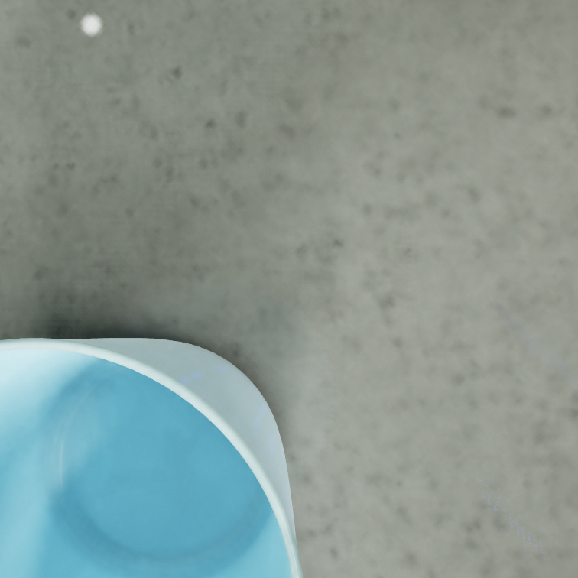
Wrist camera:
- For this image, determine the depth of the surface at (353, 135). Round it.
- about 8 in
- How far do you reckon the surface at (25, 347) is from the surface at (348, 339)? Round it.
- about 4 in
- depth of the surface at (60, 559)
Round it.
- about 8 in
- Tell me if the surface at (25, 347) is farther away than the surface at (407, 37). True or false?
- false
- What's the distance from my viewpoint to the surface at (37, 218)? Round it.
- about 8 in
- At what distance from the camera does the surface at (391, 209) appear? Round it.
- about 8 in
- Give the depth of the surface at (348, 339) relative to the camera. Round it.
- about 8 in
